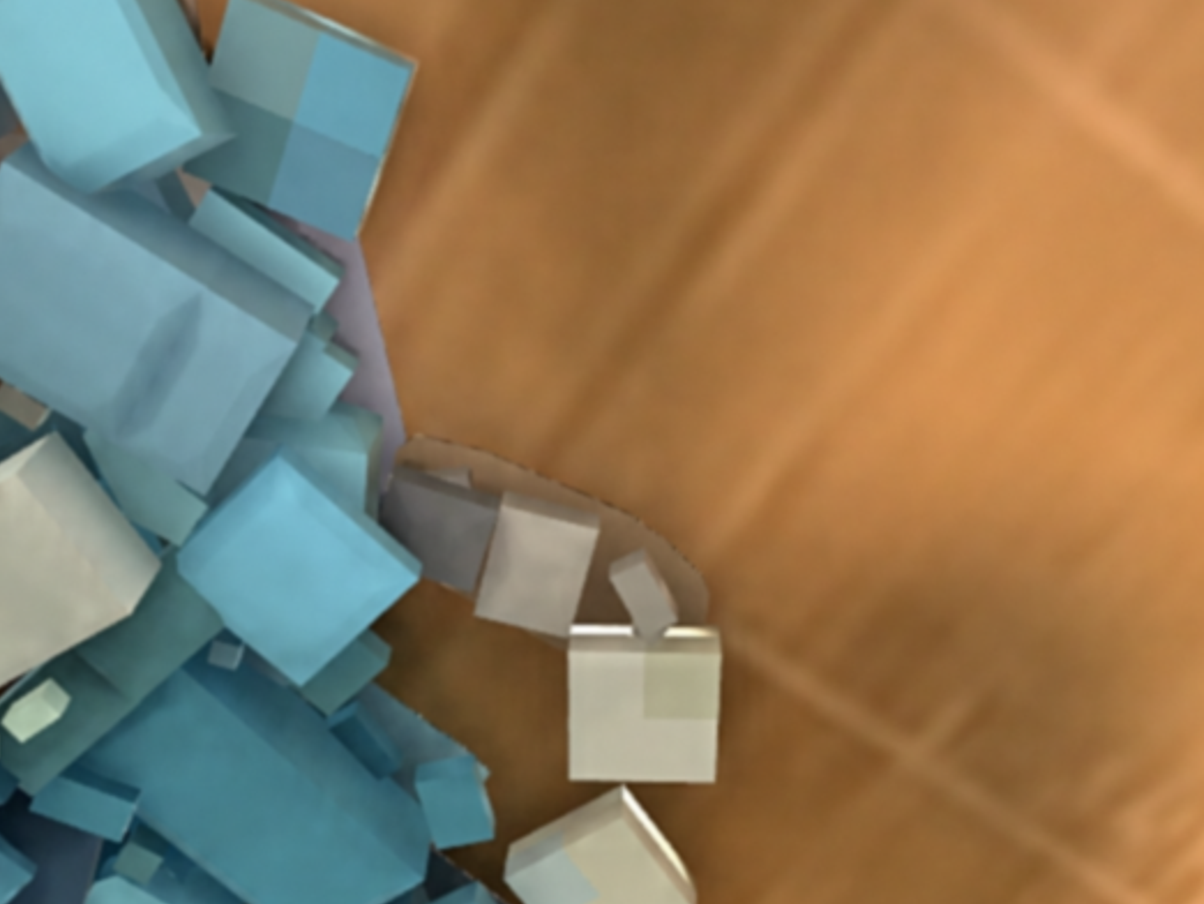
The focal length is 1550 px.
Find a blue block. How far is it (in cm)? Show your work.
Location: (310, 98)
Edges: (207, 74), (389, 150)
Apparent size = sqrt((389 - 207)^2 + (150 - 74)^2) = 197 px
Actual size: about 1.6 cm
Depth = focal length * actual size / apparent size = 1550 * 1.6 / 197 = 12.6 cm
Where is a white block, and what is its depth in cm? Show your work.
Location: (616, 736)
Edges: (569, 703), (719, 703)
Apparent size = 719 - 569 = 150 px
Actual size: about 1.5 cm
Depth = focal length * actual size / apparent size = 1550 * 1.5 / 150 = 15.5 cm
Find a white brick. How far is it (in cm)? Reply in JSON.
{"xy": [54, 586], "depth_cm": 12.9}
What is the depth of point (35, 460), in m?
0.129
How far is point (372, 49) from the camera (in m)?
0.127
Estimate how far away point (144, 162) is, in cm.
12.3
